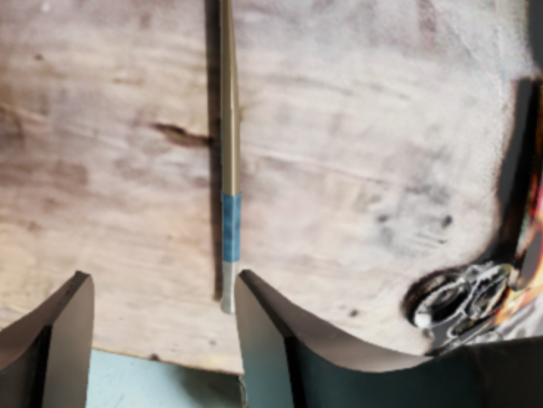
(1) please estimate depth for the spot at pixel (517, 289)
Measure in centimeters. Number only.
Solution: 28.1
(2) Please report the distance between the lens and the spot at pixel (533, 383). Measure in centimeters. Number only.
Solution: 3.7
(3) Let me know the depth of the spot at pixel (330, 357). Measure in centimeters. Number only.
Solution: 7.5
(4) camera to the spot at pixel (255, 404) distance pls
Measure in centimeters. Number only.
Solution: 11.7
